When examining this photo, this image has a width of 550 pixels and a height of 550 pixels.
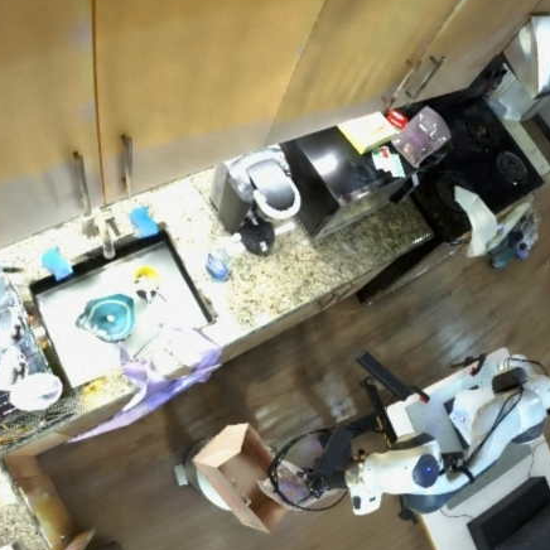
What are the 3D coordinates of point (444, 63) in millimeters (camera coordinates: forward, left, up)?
(1183, -456, 568)

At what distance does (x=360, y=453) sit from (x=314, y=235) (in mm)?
894

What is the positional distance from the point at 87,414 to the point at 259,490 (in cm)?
63.0

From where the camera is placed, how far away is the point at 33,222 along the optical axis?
88.9 centimetres

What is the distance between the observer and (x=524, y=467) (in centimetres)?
174.2

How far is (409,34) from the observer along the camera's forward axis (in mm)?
956

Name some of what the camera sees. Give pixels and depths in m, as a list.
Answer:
- purple cloth [136,371]: 1.433 m

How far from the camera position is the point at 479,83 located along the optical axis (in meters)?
2.027

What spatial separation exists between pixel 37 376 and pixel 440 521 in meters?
1.450

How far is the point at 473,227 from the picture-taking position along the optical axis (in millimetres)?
1890

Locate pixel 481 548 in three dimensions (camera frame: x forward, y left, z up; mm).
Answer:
(1538, -747, -1045)

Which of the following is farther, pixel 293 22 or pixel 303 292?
pixel 303 292

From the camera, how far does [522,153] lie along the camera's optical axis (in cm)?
216.9

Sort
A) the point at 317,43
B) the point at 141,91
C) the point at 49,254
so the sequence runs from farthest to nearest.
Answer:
the point at 49,254, the point at 317,43, the point at 141,91

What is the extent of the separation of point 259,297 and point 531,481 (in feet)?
4.338

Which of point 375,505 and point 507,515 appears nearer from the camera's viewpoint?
point 375,505

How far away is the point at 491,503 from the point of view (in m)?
1.654

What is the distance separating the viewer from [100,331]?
1.569m
